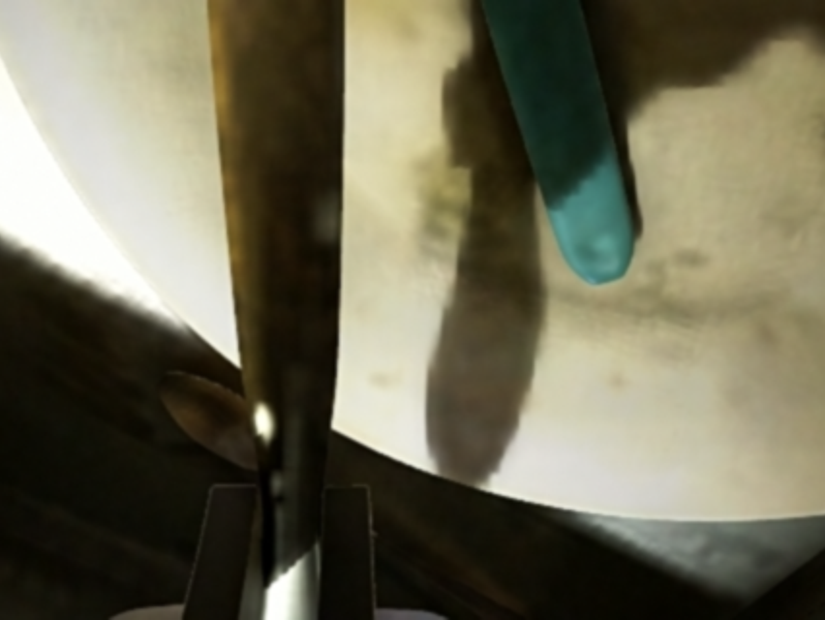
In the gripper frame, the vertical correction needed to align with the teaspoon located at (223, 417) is 31 millimetres down.
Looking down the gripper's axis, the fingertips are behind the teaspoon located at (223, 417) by 99 millimetres.
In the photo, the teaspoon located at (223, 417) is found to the left of the gripper.
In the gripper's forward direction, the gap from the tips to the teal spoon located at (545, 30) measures 46 millimetres.
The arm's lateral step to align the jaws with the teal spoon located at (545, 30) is 44 millimetres right.
